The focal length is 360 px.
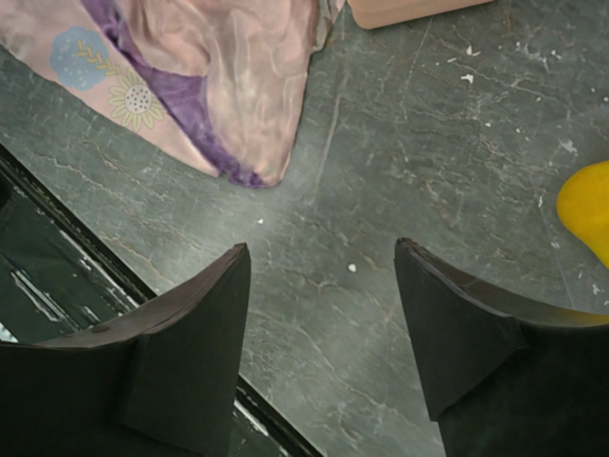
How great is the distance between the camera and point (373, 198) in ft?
1.119

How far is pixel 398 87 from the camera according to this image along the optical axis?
33.9 cm

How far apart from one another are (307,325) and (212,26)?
0.306 metres

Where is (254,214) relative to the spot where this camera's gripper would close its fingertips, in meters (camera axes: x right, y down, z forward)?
(-0.055, -0.018, 0.219)

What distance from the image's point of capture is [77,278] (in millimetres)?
384

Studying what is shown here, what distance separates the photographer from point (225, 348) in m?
0.112

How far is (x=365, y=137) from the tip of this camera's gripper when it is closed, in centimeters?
22.9

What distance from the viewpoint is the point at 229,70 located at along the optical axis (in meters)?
0.360

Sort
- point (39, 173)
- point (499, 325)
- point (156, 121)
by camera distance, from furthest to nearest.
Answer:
point (39, 173), point (156, 121), point (499, 325)

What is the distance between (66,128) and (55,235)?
0.370 feet

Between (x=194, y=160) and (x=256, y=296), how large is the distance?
0.484 feet

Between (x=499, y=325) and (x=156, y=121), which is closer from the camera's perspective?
(x=499, y=325)

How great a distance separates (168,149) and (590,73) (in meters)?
0.399

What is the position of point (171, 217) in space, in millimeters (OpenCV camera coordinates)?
(-133, -11, 373)

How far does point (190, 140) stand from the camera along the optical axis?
0.366 metres

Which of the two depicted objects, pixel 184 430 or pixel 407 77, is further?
pixel 407 77

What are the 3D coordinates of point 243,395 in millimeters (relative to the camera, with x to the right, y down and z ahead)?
(-61, 170, 374)

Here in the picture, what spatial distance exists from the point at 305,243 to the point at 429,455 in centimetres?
22.7

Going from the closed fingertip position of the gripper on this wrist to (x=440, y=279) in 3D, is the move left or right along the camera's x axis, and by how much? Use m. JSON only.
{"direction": "right", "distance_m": 0.029}

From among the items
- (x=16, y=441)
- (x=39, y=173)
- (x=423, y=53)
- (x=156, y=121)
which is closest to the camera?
(x=16, y=441)

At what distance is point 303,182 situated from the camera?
0.352 meters

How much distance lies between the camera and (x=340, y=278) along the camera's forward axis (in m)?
0.345

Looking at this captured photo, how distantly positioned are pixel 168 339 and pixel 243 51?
346 millimetres

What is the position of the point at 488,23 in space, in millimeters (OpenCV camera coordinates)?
(170, -188, 327)

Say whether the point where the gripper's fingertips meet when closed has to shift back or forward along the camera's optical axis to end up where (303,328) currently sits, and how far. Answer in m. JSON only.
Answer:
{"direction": "forward", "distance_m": 0.210}

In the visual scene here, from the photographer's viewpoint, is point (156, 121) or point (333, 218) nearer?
point (333, 218)

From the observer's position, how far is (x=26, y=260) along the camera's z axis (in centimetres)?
39.3
